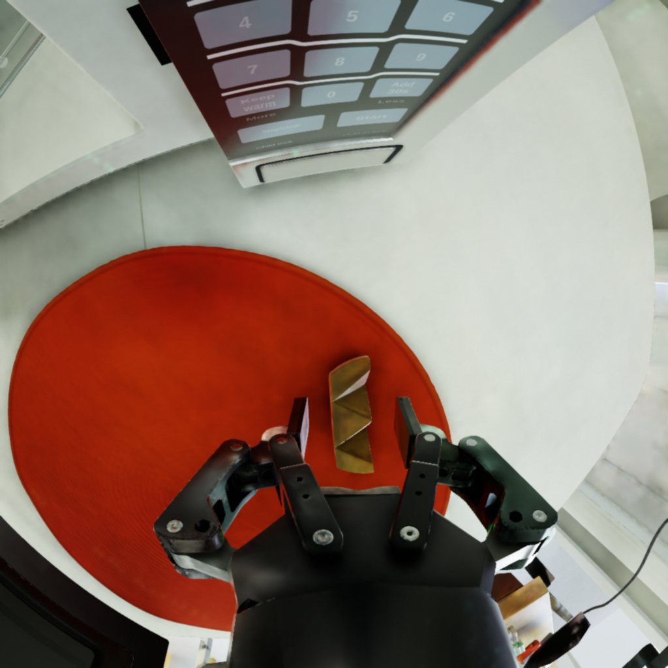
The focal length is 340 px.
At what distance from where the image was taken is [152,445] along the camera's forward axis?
199 millimetres

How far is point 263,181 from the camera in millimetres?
151

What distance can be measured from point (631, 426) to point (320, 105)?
48.72 inches

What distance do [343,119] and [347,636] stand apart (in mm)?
141

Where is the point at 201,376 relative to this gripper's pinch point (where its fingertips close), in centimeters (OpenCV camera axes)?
(-9.1, -1.8, 0.6)

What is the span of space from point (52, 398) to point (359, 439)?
224 millimetres

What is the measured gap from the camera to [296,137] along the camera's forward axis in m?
0.110

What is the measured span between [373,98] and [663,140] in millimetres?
688

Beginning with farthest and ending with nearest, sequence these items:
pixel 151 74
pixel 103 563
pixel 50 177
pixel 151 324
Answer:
pixel 103 563 → pixel 151 324 → pixel 50 177 → pixel 151 74

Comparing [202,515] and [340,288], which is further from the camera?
[340,288]

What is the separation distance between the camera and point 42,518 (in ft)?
0.649

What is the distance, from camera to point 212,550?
89mm

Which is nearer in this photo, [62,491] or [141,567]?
[62,491]

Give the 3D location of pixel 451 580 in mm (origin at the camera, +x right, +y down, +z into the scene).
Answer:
(34, 71, 75)

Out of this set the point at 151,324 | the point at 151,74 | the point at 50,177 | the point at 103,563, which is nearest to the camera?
the point at 151,74

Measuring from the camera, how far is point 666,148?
1.090 ft

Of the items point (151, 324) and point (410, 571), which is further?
point (151, 324)

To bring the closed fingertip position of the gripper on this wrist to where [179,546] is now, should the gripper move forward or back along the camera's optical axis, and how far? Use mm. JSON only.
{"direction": "back", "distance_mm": 102}

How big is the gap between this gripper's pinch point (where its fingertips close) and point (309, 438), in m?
0.042

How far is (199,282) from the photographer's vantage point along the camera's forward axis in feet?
0.607

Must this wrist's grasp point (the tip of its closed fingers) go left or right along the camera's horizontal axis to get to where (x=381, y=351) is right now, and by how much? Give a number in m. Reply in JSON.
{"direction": "right", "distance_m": 0.020}

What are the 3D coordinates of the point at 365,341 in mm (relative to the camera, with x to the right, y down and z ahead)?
(19, 5, 203)

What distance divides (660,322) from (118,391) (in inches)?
48.05

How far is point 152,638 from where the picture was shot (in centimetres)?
20.0

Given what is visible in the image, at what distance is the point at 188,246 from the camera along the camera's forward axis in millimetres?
181

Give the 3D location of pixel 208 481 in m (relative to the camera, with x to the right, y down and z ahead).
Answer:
(-0.047, 0.055, 0.112)

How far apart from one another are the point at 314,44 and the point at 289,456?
136 millimetres
